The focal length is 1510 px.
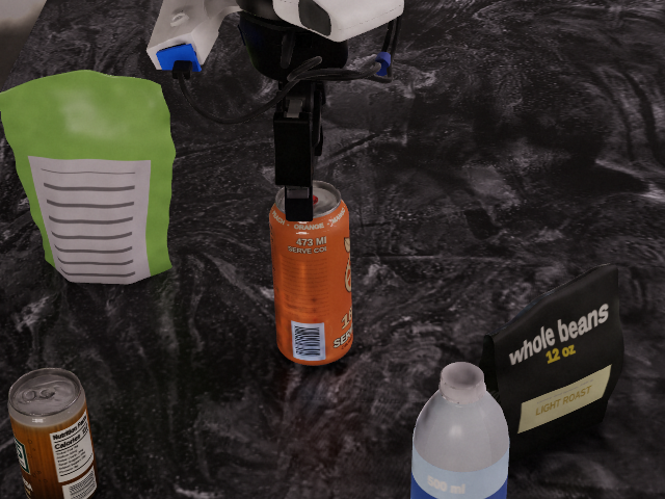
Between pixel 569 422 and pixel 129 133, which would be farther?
pixel 129 133

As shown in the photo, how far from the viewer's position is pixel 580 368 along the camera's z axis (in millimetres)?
1179

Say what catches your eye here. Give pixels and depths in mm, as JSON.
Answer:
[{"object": "small brown can", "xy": [56, 469], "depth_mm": 1140}, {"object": "green snack bag", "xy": [89, 213], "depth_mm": 1363}, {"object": "orange can", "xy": [318, 267], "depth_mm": 1237}]

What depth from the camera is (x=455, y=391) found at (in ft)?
3.172

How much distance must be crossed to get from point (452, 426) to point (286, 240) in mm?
303

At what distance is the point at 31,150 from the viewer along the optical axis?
135.1 centimetres

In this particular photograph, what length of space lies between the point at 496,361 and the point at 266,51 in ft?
0.946

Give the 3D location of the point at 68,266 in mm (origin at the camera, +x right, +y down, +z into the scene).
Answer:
(-246, 16, 1402)

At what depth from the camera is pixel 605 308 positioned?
3.858 ft

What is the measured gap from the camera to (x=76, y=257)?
139.3cm

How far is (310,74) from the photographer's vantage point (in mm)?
1079

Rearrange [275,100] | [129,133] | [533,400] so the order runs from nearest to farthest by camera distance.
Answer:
[275,100], [533,400], [129,133]

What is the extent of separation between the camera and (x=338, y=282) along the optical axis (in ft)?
4.121

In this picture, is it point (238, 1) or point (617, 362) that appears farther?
point (617, 362)

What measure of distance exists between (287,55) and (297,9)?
1.31 inches

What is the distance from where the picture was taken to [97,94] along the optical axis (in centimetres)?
132.0

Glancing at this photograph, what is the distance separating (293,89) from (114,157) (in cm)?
26.0

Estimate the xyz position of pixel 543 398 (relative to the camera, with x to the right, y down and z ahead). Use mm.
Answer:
(164, 116, 1172)
